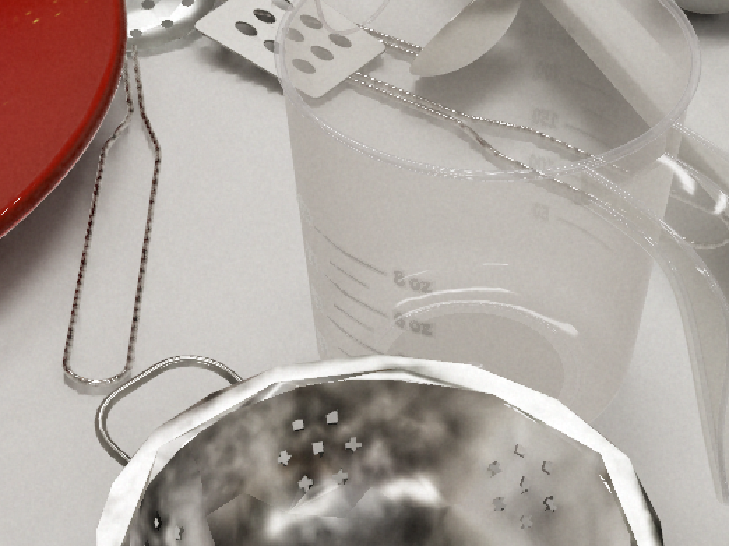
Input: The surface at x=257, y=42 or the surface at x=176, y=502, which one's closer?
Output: the surface at x=176, y=502
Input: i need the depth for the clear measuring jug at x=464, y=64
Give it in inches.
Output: 21.5 inches
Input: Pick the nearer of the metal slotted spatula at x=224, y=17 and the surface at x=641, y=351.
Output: the surface at x=641, y=351
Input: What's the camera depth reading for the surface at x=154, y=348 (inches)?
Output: 22.0 inches
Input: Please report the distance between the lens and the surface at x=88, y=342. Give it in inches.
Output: 22.0 inches
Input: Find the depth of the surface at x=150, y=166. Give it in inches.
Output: 24.0 inches
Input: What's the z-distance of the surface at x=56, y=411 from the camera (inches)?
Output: 21.4 inches
